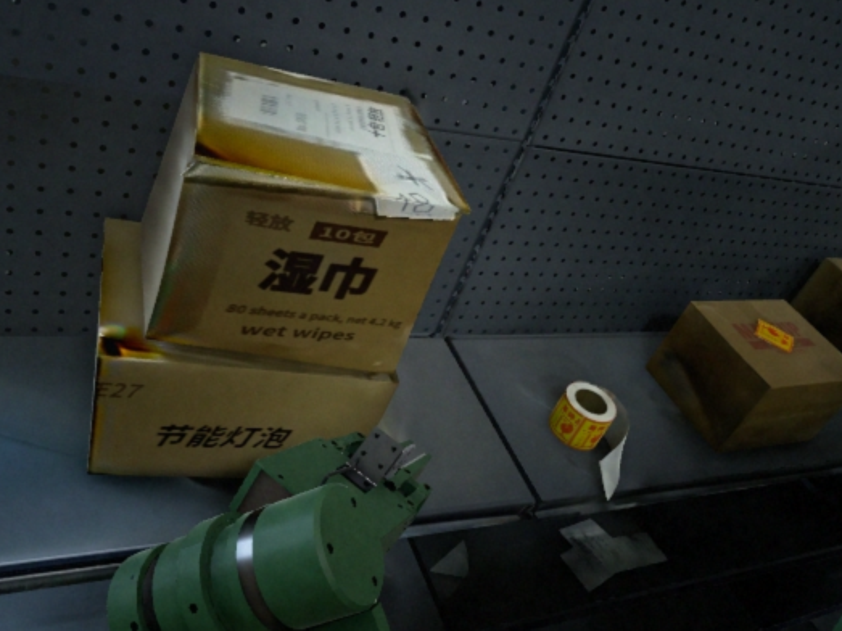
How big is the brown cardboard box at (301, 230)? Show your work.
Actual size ≈ 24.8 cm
Edges: (274, 357), (334, 81)
Size in the image = √((334 − 274)² + (357 − 81)²) = 282 px
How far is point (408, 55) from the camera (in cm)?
75.5
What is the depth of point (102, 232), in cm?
76.4
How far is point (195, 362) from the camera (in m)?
0.640
